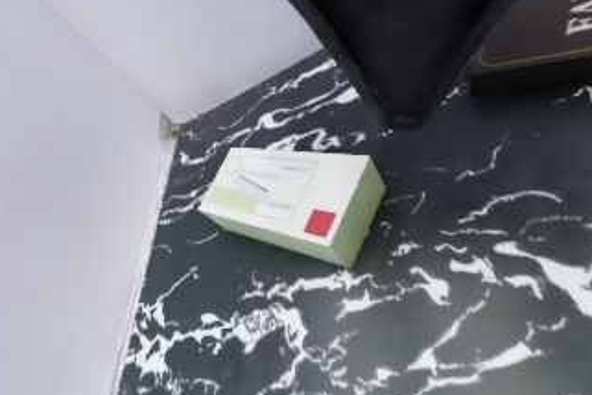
1. Wider than 10 cm? I mean the small white box seen at 283,183. (yes/no)
No
